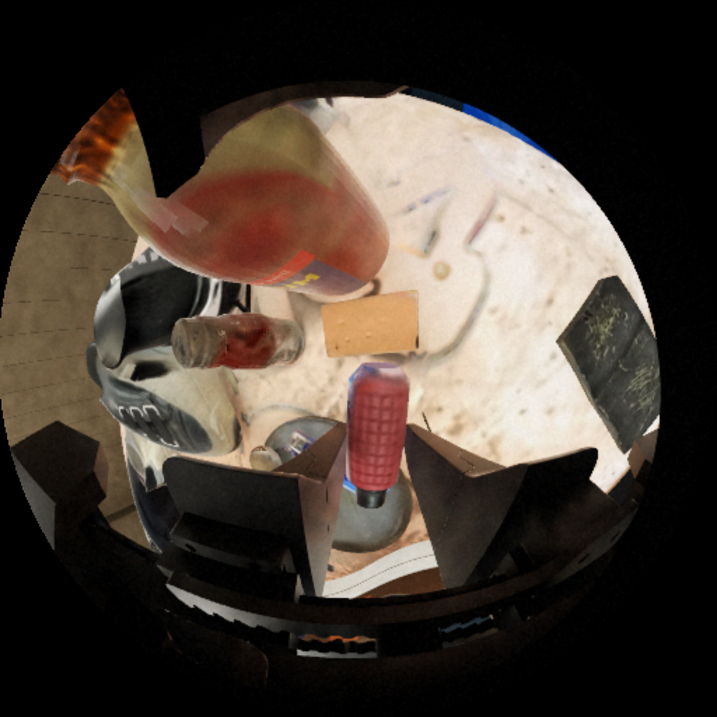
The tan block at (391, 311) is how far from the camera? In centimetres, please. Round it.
14 cm
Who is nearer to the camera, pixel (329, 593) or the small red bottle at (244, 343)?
The small red bottle at (244, 343)
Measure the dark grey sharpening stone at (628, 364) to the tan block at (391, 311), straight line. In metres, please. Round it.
0.16 m
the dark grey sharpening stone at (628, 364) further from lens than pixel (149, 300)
Nope
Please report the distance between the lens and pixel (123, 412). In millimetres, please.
173 mm
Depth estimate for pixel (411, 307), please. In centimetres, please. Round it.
14 cm
